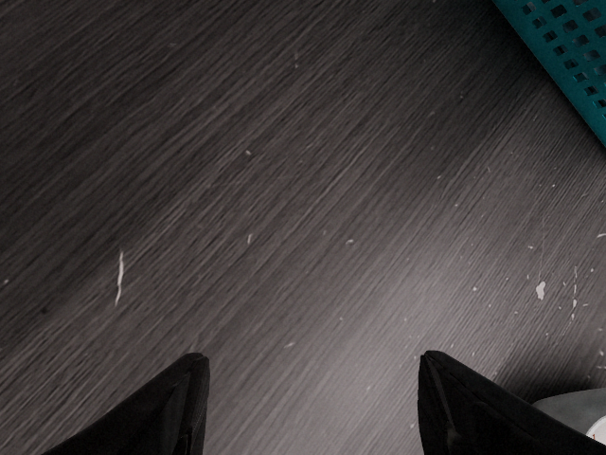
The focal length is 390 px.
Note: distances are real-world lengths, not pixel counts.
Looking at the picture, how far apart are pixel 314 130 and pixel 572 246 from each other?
18.7 cm

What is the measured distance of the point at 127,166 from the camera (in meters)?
0.177

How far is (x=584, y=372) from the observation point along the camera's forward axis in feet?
0.827

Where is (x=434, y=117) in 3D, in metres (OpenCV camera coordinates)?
(0.077, -0.065, 0.232)

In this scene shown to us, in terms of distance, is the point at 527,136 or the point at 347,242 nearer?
the point at 347,242

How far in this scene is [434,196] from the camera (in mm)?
228

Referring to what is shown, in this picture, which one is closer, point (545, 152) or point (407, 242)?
point (407, 242)

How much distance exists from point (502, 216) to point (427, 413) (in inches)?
7.58

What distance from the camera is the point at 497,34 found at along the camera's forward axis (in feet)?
0.827

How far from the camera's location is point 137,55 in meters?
0.183

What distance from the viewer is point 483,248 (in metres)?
0.235

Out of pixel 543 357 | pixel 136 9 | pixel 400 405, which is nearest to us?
pixel 136 9

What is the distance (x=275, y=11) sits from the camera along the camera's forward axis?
0.206 meters

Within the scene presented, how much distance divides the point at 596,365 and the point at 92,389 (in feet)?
0.966

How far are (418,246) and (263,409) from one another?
0.119 meters

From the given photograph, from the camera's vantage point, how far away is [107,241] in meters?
0.172

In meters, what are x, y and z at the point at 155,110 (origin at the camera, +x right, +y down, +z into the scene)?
(-0.070, -0.056, 0.183)
